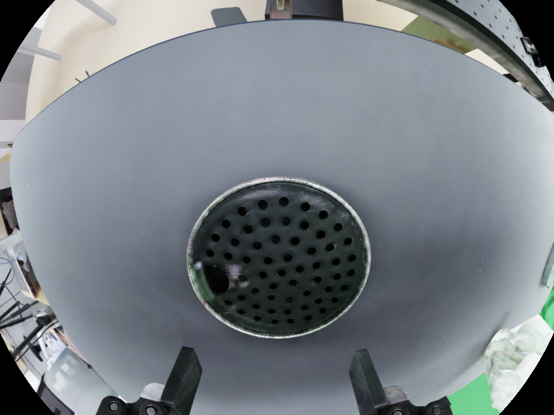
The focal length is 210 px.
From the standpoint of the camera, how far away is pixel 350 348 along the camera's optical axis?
156 millimetres

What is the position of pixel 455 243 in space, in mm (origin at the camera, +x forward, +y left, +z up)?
(133, -154, -32)

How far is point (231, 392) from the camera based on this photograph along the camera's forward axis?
175 millimetres

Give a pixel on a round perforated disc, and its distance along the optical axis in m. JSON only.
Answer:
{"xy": [309, 235], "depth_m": 0.090}

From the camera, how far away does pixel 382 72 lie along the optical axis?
0.338 feet

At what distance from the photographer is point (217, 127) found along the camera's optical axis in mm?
111

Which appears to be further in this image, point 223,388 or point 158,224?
point 223,388

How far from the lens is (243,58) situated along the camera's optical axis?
0.10 m

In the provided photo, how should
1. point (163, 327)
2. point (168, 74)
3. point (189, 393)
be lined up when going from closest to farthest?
point (189, 393) → point (168, 74) → point (163, 327)

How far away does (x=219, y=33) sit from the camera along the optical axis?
0.315 ft

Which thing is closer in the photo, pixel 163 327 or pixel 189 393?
pixel 189 393

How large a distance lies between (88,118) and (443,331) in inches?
16.17

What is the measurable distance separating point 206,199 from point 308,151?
67mm

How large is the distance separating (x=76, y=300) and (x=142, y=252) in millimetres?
155

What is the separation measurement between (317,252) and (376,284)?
3.22 inches

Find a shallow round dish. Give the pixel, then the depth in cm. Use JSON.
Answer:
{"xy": [315, 327], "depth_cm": 10.2}

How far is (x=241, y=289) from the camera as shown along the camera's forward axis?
0.10 metres

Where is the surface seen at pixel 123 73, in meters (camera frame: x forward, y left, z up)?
(0.098, 0.109, 0.095)

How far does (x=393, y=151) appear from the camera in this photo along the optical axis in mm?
116
